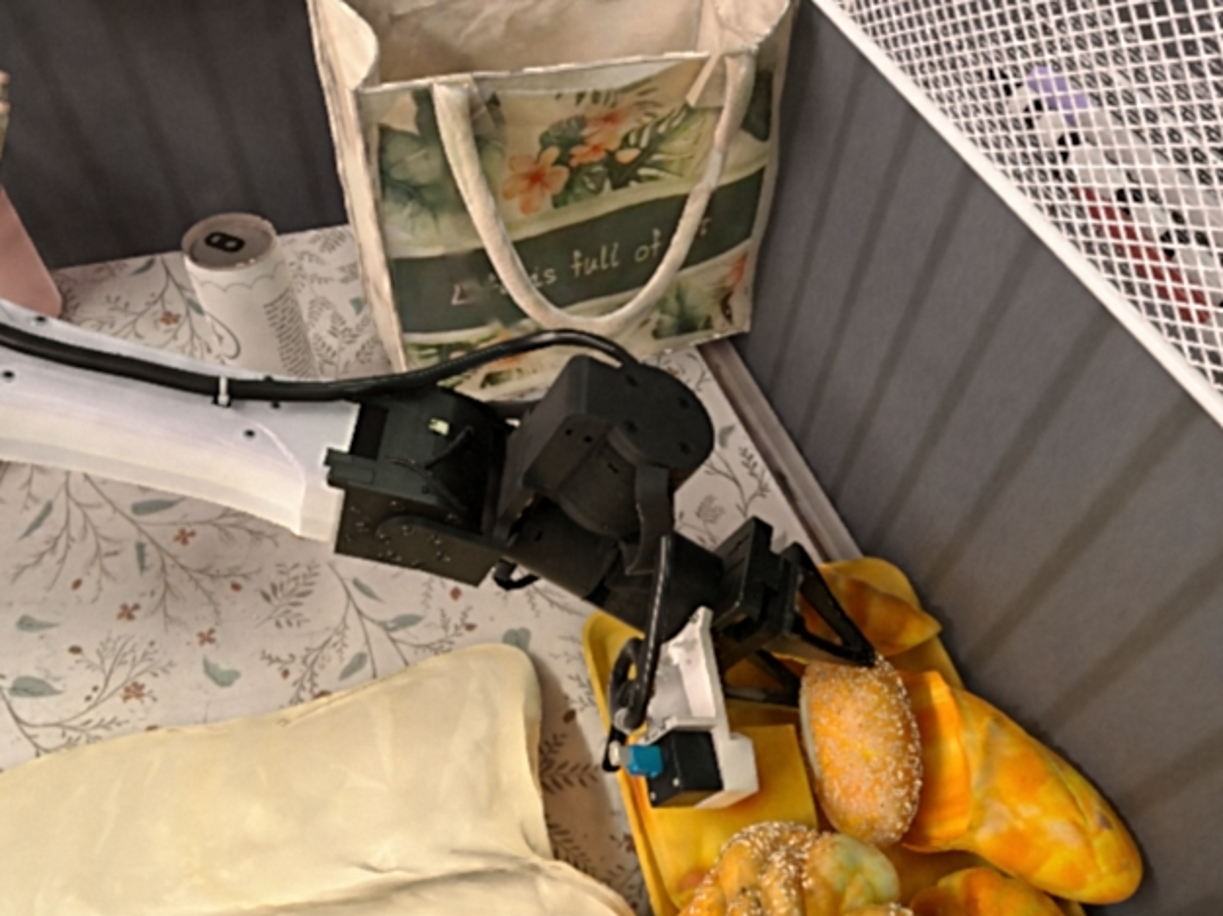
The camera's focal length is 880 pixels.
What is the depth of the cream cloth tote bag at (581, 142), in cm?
59.6
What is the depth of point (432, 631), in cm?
55.9
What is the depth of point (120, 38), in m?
0.67
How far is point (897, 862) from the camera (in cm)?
49.1
